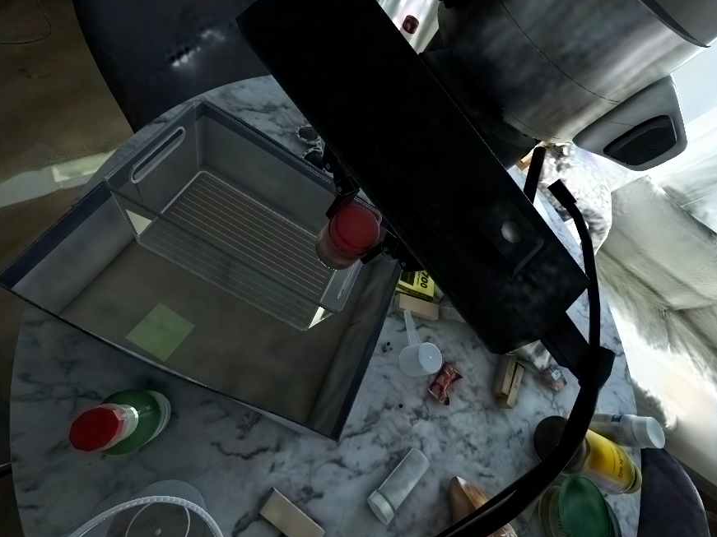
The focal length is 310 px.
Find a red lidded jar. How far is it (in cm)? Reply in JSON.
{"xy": [326, 251], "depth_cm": 28.9}
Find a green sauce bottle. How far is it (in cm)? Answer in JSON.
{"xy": [137, 431], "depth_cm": 24.0}
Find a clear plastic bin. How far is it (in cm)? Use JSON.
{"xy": [253, 191], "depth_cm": 45.2}
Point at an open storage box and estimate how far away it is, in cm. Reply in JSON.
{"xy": [151, 296], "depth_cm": 37.3}
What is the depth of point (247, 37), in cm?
10.6
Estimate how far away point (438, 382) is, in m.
0.48
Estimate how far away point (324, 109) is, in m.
0.10
